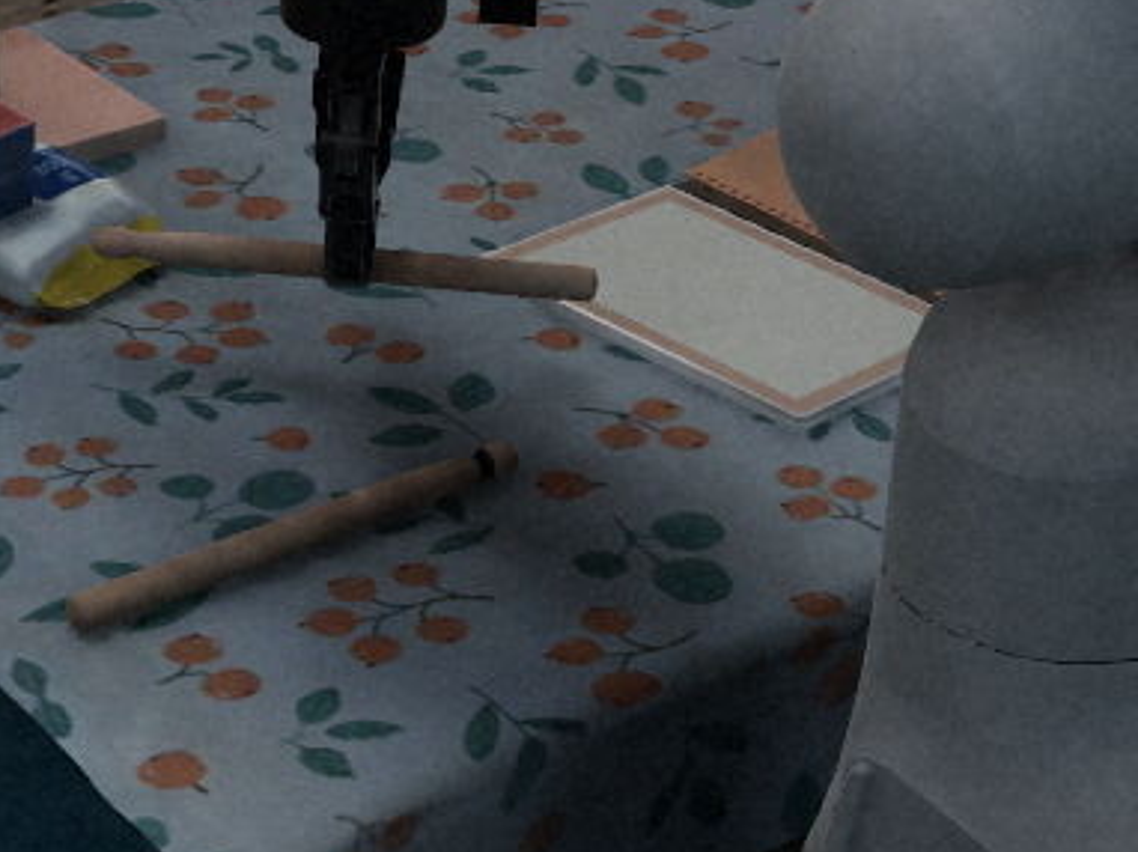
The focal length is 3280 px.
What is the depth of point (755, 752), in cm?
137.9
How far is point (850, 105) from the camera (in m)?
0.950
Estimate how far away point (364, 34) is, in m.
1.432
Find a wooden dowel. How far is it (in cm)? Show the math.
Position in the image: (516, 275)
Endpoints: (372, 265), (598, 284)
Size in the image = √((598 − 372)² + (284 − 265)²) = 227 px
True size ≈ 10.4 cm
Distance from the camera = focal length × true size ÷ size in the image = 3280 × 10.4 ÷ 227 = 150.3 cm
